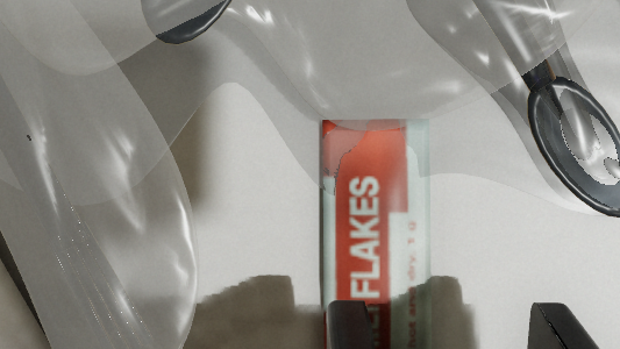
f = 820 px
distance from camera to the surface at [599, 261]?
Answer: around 196 mm
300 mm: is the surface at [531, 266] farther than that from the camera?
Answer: no
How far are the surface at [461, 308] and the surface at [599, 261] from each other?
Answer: around 35 mm
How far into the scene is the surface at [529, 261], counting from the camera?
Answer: around 195 mm
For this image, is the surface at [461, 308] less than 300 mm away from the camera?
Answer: yes
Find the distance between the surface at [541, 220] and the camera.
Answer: around 196 mm
